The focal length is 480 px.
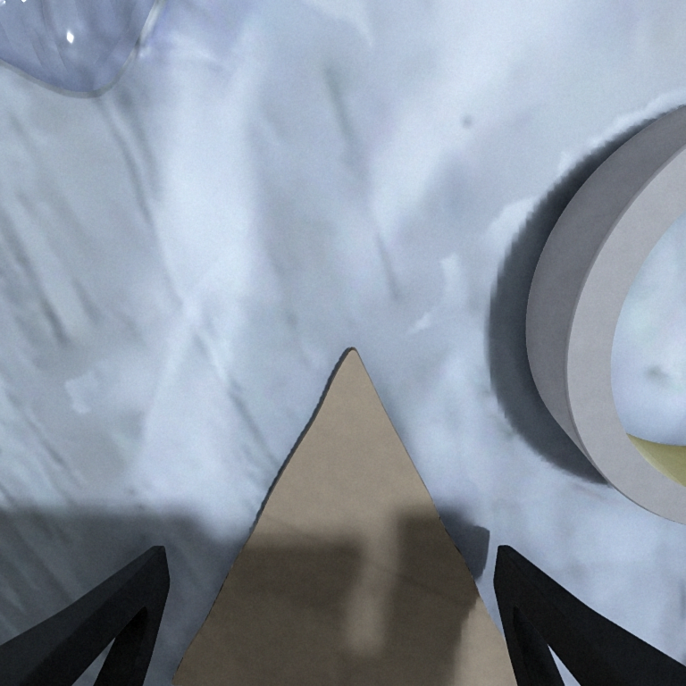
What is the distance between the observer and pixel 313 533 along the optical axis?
0.134 metres

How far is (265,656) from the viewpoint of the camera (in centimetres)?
15.0

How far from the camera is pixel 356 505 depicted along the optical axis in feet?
0.429

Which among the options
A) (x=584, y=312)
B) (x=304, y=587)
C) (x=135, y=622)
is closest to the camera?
(x=584, y=312)

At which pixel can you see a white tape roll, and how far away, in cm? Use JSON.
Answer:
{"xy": [563, 285], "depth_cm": 9.6}

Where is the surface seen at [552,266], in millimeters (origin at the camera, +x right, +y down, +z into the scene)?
(45, -16, 103)

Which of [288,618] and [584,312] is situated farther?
[288,618]

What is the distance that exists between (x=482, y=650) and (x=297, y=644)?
0.057 meters

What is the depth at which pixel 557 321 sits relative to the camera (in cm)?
9.7

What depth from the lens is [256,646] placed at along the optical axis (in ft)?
0.489

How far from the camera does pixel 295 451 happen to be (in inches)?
4.94

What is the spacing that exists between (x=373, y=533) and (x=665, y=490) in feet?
0.234

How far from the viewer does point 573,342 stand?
0.306 ft

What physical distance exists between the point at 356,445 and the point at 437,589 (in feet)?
0.178

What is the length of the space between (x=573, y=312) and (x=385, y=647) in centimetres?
11.9

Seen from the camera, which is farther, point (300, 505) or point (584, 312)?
point (300, 505)

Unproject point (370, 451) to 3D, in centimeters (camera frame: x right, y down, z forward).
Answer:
(0.7, 2.8, 12.5)

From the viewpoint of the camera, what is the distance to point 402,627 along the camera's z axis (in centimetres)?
14.6
